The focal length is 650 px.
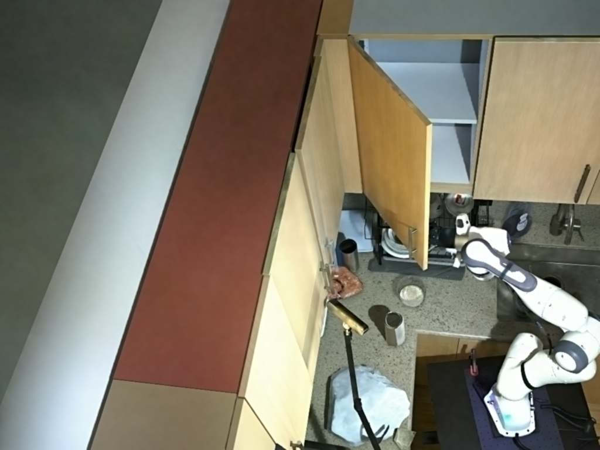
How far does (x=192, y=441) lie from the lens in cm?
133.1

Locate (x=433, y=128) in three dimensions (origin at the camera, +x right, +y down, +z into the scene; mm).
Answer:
(530, -383, 2588)

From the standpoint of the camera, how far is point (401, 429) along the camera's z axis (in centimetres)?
258.6

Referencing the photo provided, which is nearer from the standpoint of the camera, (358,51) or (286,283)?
(286,283)

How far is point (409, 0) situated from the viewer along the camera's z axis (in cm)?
195.5

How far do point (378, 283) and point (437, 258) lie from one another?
291 millimetres

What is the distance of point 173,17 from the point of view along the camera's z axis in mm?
1665

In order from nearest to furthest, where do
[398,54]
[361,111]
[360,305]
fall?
[361,111]
[398,54]
[360,305]

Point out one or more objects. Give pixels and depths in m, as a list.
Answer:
- clear plastic food container (405,280): 2.906 m
- cupboard door (392,144): 1.983 m

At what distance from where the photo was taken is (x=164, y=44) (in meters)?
1.625

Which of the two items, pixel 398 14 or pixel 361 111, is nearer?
pixel 398 14

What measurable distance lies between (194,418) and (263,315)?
0.266 meters

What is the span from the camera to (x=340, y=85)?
2067mm

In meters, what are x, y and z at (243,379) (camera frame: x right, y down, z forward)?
(-0.120, 0.330, 1.386)

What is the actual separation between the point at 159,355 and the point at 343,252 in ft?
5.010

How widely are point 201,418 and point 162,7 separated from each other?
975 millimetres

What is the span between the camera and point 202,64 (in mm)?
1884

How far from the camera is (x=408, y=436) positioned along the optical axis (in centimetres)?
258.4
